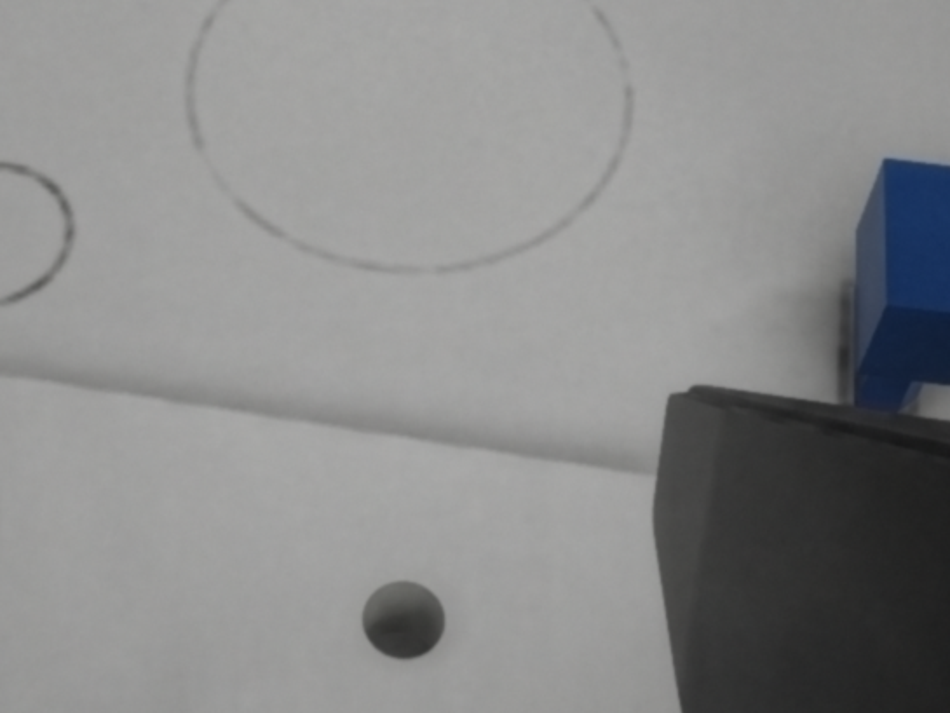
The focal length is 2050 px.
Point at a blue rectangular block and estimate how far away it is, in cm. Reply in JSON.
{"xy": [921, 260], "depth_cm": 23.9}
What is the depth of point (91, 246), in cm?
27.0
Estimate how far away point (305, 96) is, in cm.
28.5
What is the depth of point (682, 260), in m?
0.27
